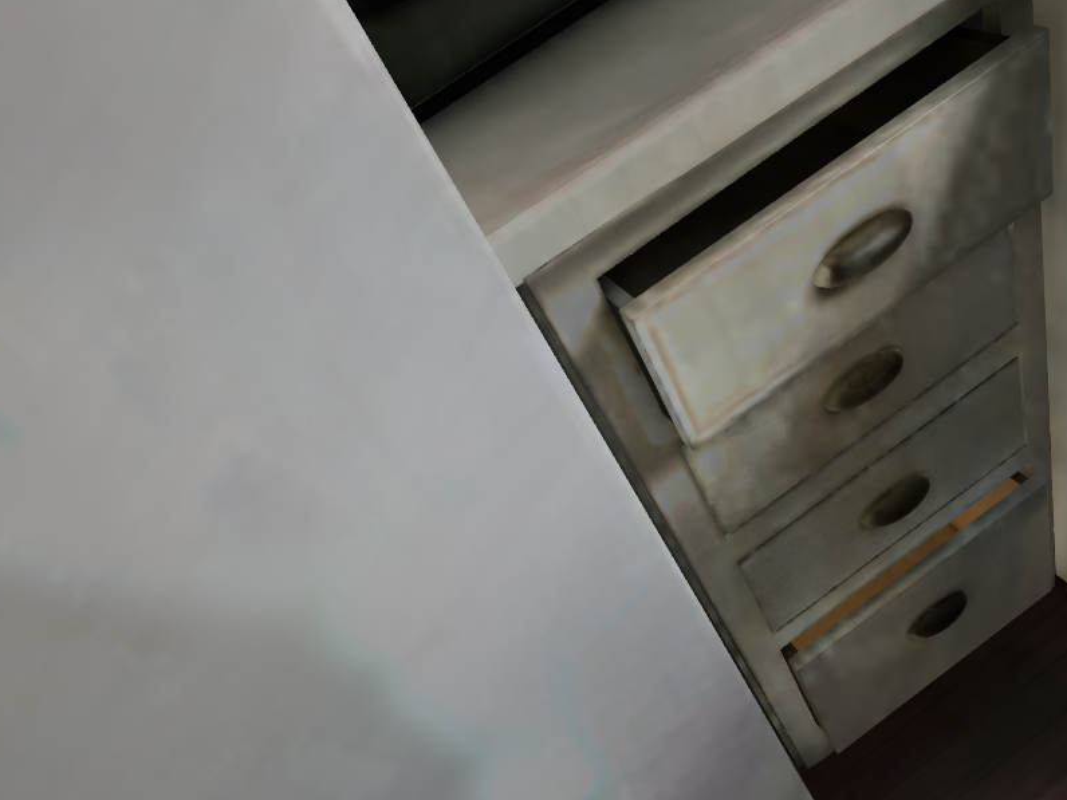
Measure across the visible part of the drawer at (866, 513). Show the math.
True size ≈ 33.8 cm
Opposite edges: (754, 597), (1021, 400)
Apparent size = √((1021 − 754)² + (597 − 400)²) = 332 px
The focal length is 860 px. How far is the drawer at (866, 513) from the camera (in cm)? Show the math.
Depth = focal length × true size ÷ apparent size = 860 × 33.8 ÷ 332 = 87.6 cm
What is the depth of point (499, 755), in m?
0.54
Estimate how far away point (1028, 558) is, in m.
1.00
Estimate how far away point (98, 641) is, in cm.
36.7
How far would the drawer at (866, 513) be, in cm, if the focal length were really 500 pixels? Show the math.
Depth = focal length × true size ÷ apparent size = 500 × 33.8 ÷ 332 = 50.9 cm
